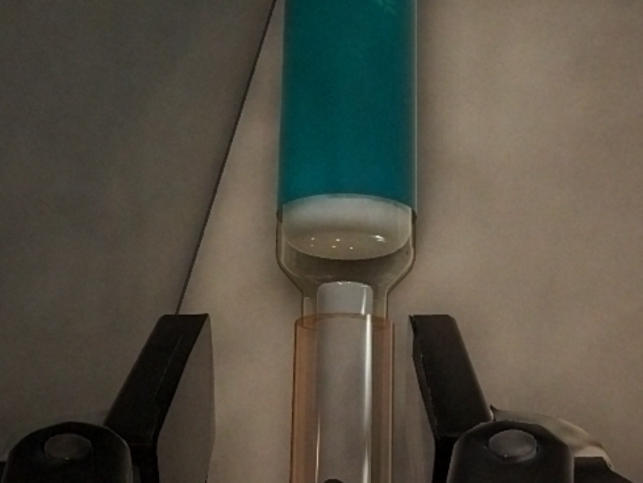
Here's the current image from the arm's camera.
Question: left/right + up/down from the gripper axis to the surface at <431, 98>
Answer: 0.8in to the right; 1.3in up

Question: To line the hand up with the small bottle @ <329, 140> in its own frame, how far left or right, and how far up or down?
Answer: 0.1in to the right; 1.2in up

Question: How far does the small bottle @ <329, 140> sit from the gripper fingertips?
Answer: 1.4in

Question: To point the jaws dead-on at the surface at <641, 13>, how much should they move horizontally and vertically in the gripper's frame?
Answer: 2.2in to the right; 1.9in up

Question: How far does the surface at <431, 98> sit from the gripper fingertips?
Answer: 2.3in

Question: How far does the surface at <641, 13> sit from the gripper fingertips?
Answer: 3.4in

